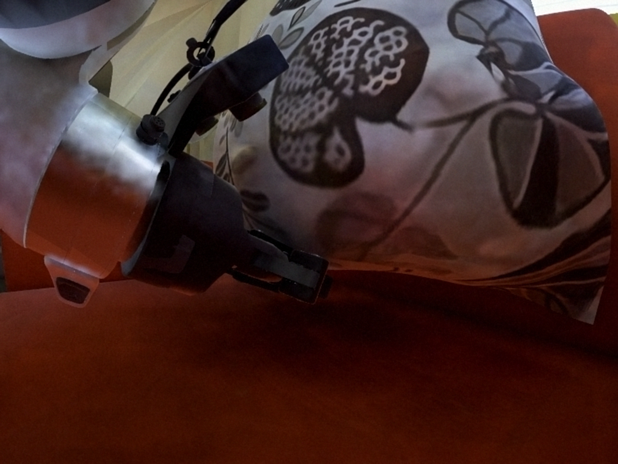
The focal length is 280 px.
- For the surface at 264,388 and the surface at 267,318, which is farther from the camera?
- the surface at 267,318
- What is the distance between the surface at 278,29 and the surface at 381,235, measured point to point? [cm]
- roughly 17.7cm
- At what distance from the camera does the surface at 192,55 appear? [cm]
- roughly 12.1cm
- Is the camera closer to the surface at 161,294 than to the surface at 508,377?
- no
- Can you tell me which is farther away, the surface at 278,29 or the surface at 381,235?
- the surface at 278,29
- The surface at 508,377 to the surface at 264,388, how far? [cm]
- roughly 13.9cm
